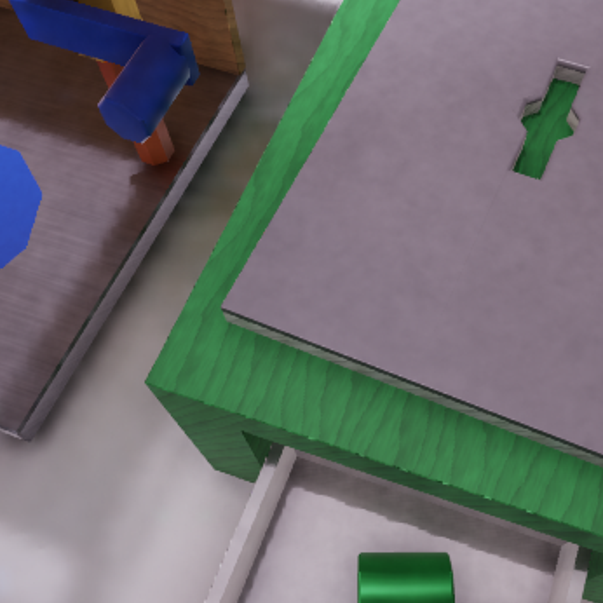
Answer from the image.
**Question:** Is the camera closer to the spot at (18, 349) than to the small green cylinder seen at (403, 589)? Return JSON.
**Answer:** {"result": false}

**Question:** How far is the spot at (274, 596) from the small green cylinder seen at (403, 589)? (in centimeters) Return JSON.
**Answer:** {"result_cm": 4.5}

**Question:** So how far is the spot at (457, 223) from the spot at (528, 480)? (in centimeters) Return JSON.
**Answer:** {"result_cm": 6.7}

